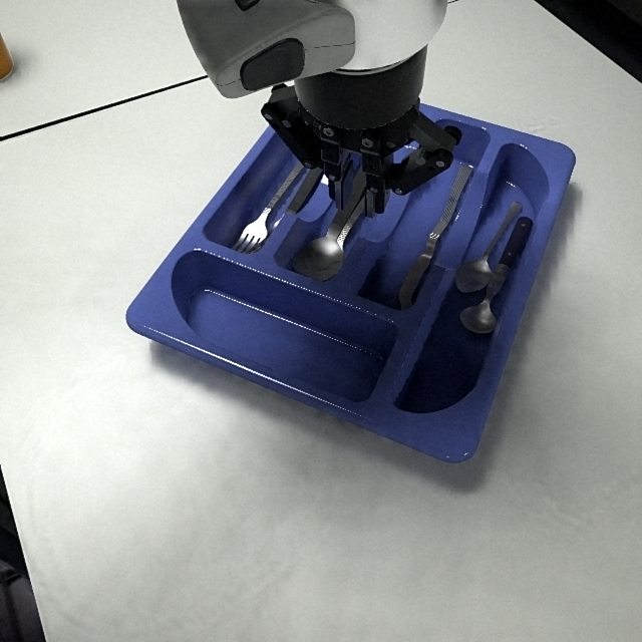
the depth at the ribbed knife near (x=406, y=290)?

about 55.5 centimeters

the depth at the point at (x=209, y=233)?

about 55.0 centimeters

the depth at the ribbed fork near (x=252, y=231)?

about 59.3 centimeters

